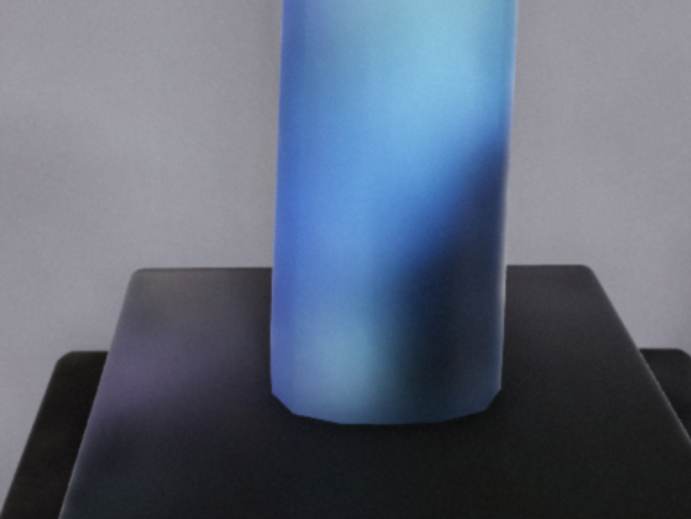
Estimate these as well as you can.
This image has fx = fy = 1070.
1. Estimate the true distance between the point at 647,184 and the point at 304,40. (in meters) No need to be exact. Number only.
0.10
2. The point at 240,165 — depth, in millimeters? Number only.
157
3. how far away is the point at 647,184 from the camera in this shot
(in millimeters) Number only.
156
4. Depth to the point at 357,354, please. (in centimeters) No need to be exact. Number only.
8
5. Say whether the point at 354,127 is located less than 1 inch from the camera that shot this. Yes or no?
no
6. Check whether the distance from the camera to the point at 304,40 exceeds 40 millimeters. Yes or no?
yes
